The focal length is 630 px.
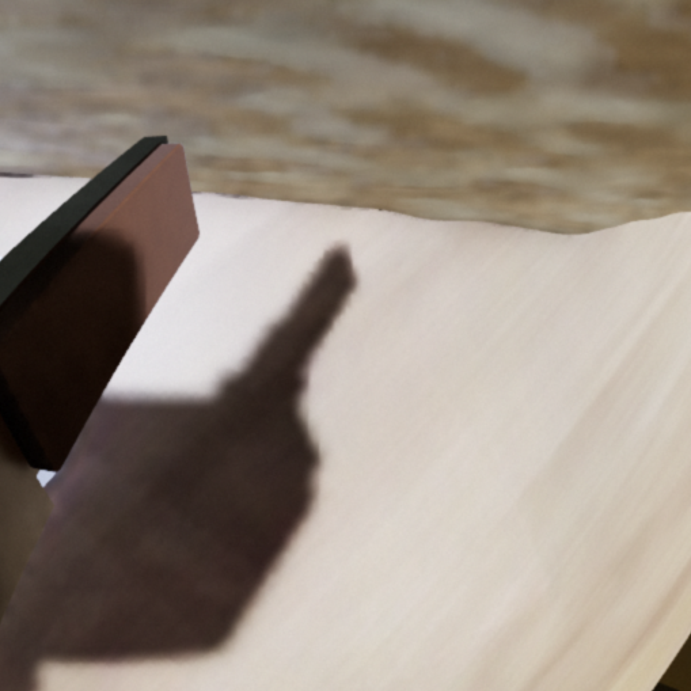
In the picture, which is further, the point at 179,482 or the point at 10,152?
the point at 179,482

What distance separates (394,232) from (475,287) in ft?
0.126

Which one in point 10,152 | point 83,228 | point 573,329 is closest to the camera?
point 83,228

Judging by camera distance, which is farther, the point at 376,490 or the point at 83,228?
the point at 376,490

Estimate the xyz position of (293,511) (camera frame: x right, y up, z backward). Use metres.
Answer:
(-0.018, -0.054, -0.200)

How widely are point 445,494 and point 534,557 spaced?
55 mm

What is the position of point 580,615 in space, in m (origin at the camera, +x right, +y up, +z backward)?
(0.099, -0.126, -0.252)

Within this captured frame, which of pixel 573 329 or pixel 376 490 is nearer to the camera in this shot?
pixel 376 490

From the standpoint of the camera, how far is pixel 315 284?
20.1 cm

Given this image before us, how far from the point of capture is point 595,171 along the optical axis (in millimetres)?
144

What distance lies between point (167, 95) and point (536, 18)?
0.224 ft

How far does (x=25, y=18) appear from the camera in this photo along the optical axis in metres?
0.071

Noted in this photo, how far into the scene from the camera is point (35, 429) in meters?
0.053

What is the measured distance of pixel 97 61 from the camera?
87 millimetres

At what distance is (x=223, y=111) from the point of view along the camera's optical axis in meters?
0.113

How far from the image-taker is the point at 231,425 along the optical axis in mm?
191

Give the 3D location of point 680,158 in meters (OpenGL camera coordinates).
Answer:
(0.079, 0.043, -0.128)

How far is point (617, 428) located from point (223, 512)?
171 millimetres

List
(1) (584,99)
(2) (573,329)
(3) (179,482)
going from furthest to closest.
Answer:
(2) (573,329)
(3) (179,482)
(1) (584,99)

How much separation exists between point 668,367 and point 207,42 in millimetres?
265

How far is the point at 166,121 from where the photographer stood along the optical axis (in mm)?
120

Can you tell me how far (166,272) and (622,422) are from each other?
235 millimetres

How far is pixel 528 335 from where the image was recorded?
0.775ft
